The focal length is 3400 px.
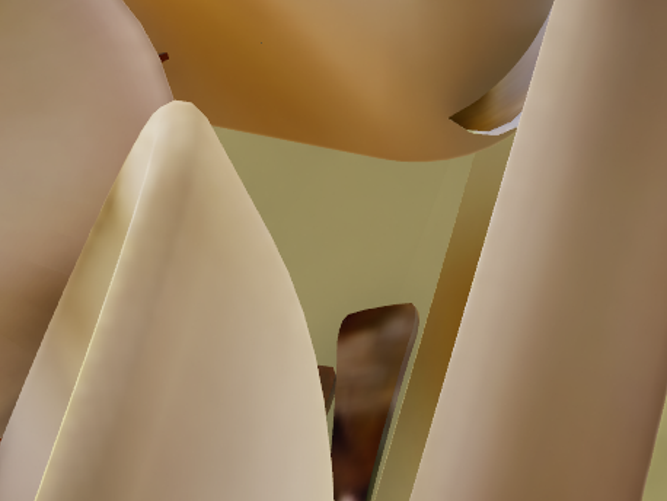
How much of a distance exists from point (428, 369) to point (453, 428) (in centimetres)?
18.1

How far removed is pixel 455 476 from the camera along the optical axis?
21.9 centimetres

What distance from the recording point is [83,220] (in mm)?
321

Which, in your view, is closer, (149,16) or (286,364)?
(286,364)

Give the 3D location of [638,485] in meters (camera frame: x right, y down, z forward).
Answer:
(0.020, 0.015, 0.222)

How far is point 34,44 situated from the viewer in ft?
1.106

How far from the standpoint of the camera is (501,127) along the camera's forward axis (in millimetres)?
363

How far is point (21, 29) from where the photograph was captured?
1.111 feet

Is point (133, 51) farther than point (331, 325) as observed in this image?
No

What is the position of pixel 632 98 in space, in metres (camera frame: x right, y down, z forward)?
(0.021, -0.011, 0.243)

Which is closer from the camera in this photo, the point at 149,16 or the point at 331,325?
the point at 149,16

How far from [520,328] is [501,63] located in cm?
14.5

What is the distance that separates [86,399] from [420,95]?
17.4 cm

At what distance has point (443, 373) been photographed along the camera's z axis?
40.2 cm

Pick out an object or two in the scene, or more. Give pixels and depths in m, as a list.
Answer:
- cream pointed kitchenware [187,361]: 0.209 m

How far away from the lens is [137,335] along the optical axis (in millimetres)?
205

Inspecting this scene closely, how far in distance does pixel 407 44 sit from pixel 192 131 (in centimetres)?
13.5

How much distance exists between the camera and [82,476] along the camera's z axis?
0.196 metres
